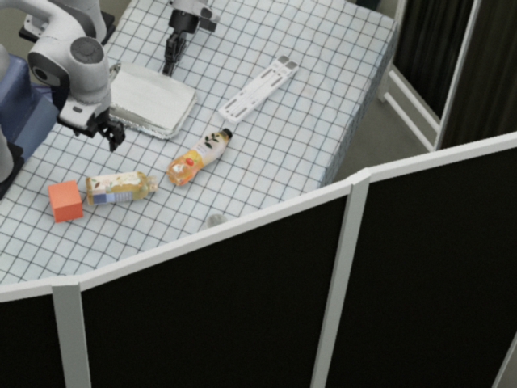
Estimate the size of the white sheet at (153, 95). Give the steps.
Real size ≈ 21.4 cm
Edges: (116, 76), (184, 111)
Size in pixels = sqrt((184 - 116)^2 + (111 - 76)^2) = 76 px
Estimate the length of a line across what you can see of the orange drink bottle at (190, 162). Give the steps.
Real size ≈ 19.3 cm
Edges: (169, 179), (226, 134)
Size in pixels = sqrt((226 - 169)^2 + (179 - 134)^2) = 73 px
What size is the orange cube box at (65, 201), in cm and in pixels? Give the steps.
Real size ≈ 9.5 cm
Edges: (61, 182), (69, 219)
Size in pixels = sqrt((69 - 61)^2 + (219 - 182)^2) = 38 px
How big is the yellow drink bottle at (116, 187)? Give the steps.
Real size ≈ 16.1 cm
Edges: (86, 191), (150, 183)
Size in pixels = sqrt((150 - 86)^2 + (191 - 183)^2) = 64 px
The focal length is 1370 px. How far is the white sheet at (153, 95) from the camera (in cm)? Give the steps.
Depth = focal length * real size / size in pixels = 1370 * 21.4 / 76 = 385.8 cm
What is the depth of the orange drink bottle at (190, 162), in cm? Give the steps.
Depth = focal length * real size / size in pixels = 1370 * 19.3 / 73 = 362.2 cm
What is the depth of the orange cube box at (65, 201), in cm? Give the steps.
Depth = focal length * real size / size in pixels = 1370 * 9.5 / 38 = 342.5 cm
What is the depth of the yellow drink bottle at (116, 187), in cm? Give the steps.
Depth = focal length * real size / size in pixels = 1370 * 16.1 / 64 = 344.6 cm
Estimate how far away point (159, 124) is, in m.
3.614
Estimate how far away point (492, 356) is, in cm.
324.6
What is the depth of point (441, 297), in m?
2.872
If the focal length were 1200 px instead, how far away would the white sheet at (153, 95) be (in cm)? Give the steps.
Depth = focal length * real size / size in pixels = 1200 * 21.4 / 76 = 337.9 cm
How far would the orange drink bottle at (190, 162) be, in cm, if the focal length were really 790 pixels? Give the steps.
Depth = focal length * real size / size in pixels = 790 * 19.3 / 73 = 208.9 cm
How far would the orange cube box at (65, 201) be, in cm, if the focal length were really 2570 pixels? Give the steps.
Depth = focal length * real size / size in pixels = 2570 * 9.5 / 38 = 642.5 cm
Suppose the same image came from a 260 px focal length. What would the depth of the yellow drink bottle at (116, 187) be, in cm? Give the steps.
Depth = focal length * real size / size in pixels = 260 * 16.1 / 64 = 65.4 cm
